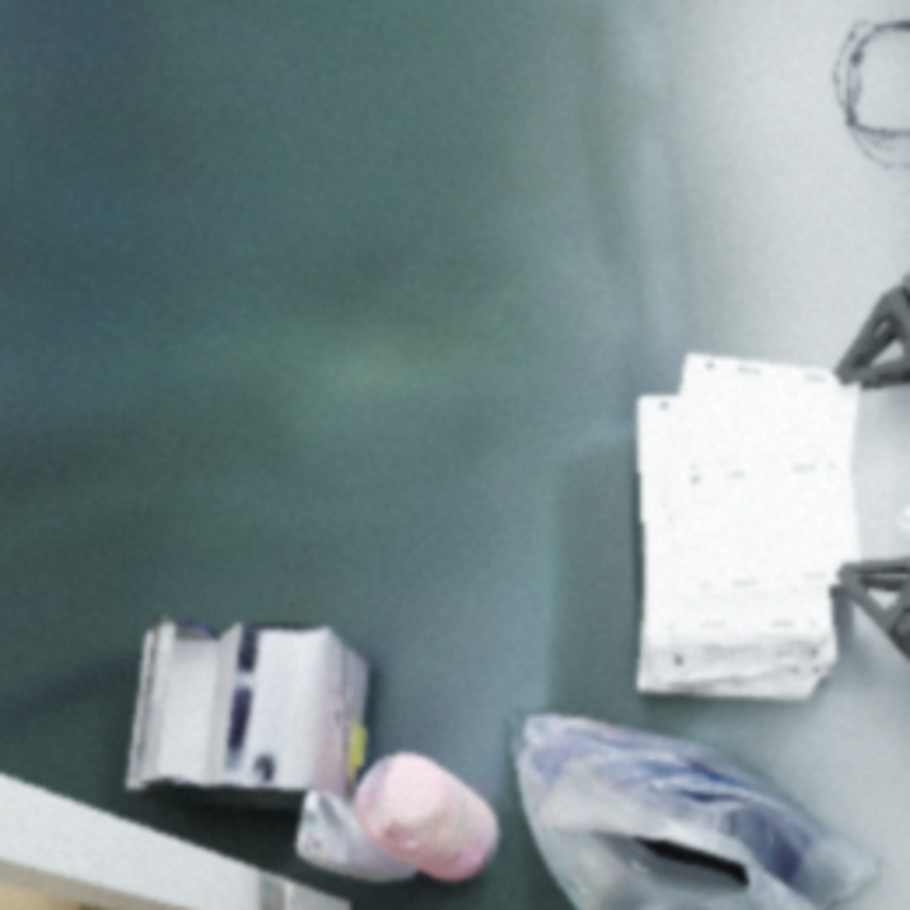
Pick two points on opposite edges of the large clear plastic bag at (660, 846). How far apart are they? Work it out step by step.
Real size ≈ 26.8 cm
Opposite edges: (528, 817), (853, 890)
Apparent size = sqrt((853 - 528)^2 + (890 - 817)^2) = 333 px
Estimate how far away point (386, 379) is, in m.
1.735
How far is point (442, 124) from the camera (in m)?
1.790
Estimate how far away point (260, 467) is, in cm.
172.1
